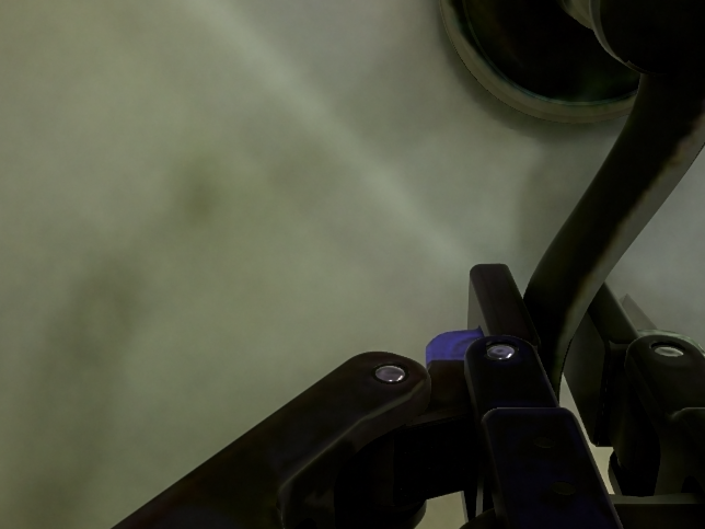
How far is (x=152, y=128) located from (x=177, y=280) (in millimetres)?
39

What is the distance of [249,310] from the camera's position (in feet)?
0.659

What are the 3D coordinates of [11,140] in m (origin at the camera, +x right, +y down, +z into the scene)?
(-0.080, -0.029, 0.184)

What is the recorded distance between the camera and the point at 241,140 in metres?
0.182

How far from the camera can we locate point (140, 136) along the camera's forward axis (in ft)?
0.599

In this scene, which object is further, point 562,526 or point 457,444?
point 457,444

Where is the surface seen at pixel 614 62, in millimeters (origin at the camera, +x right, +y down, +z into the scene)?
(57, -44, 166)

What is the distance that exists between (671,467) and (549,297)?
0.145 ft

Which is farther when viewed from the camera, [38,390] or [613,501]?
[38,390]

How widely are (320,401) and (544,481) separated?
1.41 inches

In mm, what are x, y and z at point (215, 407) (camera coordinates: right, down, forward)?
(-38, 40, 213)

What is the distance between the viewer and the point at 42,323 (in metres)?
0.204

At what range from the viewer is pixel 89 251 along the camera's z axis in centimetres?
19.5

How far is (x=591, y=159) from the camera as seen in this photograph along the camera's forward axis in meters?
0.182

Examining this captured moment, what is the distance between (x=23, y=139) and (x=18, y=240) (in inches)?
1.03

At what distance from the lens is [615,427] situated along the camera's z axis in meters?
0.129

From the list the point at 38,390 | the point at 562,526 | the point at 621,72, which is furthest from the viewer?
the point at 38,390

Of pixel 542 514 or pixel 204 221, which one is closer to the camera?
pixel 542 514

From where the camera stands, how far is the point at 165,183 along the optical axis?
0.187 m

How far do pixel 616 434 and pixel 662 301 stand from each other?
3.07 inches

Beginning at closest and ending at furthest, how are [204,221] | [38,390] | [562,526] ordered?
1. [562,526]
2. [204,221]
3. [38,390]

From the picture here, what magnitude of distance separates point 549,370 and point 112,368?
123mm

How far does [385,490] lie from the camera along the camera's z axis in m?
0.117
